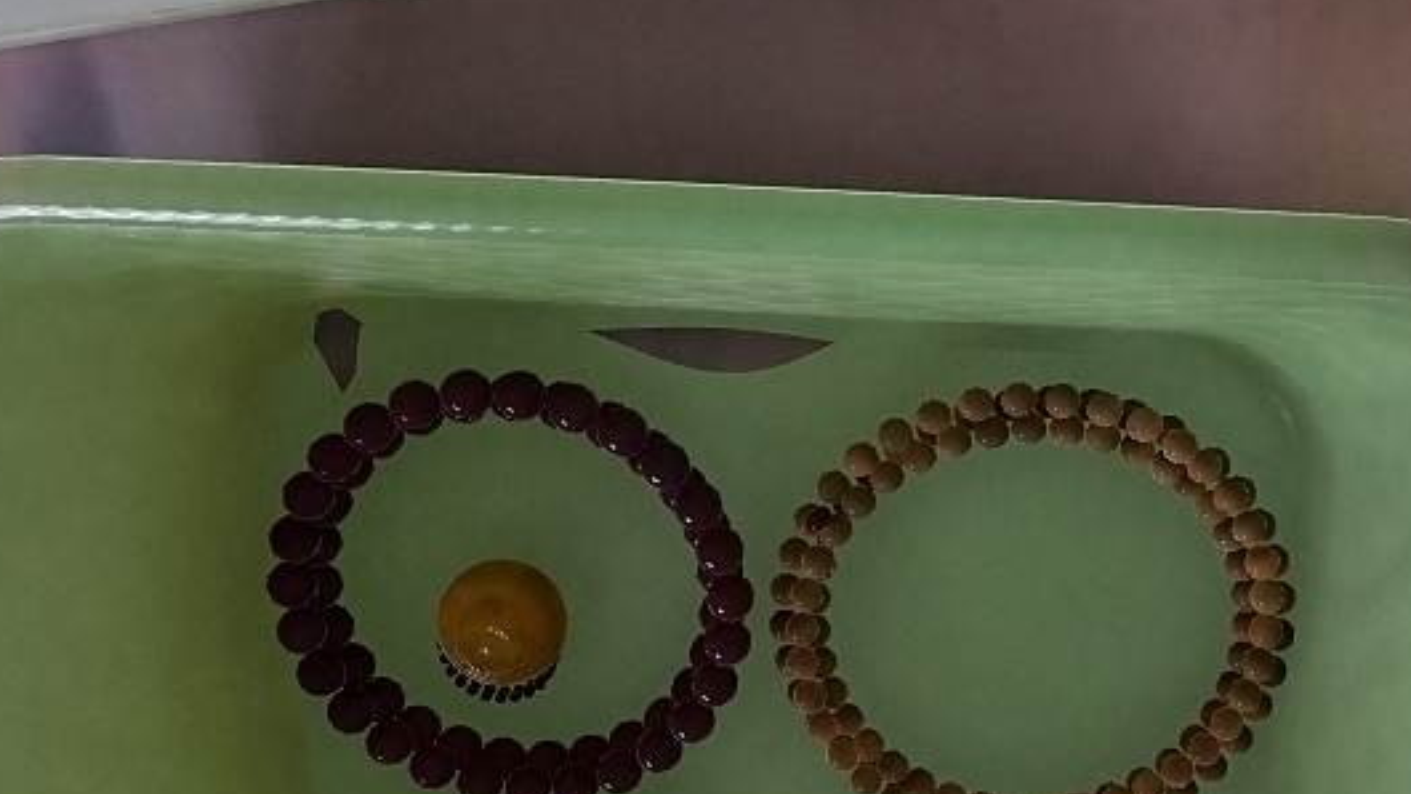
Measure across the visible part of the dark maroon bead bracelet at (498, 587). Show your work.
Real size ≈ 5.8 cm
Endpoints: (276, 566), (750, 611)
Size in pixels = sqrt((750 - 276)^2 + (611 - 566)^2) = 476 px
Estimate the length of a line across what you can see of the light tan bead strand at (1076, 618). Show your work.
Real size ≈ 6.2 cm
Endpoints: (772, 618), (1274, 618)
Size in pixels = 1274 - 772 = 502 px
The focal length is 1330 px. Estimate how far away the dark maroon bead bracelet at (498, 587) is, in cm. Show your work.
Distance = focal length * real size / size in pixels = 1330 * 5.8 / 476 = 16.2 cm
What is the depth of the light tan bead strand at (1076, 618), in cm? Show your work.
Distance = focal length * real size / size in pixels = 1330 * 6.2 / 502 = 16.4 cm
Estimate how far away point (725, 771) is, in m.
0.183
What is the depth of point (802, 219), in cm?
10.8
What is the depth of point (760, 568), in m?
0.173
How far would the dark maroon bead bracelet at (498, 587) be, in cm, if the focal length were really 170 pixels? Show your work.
Distance = focal length * real size / size in pixels = 170 * 5.8 / 476 = 2.1 cm
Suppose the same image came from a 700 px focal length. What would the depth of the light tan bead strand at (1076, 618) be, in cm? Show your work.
Distance = focal length * real size / size in pixels = 700 * 6.2 / 502 = 8.6 cm
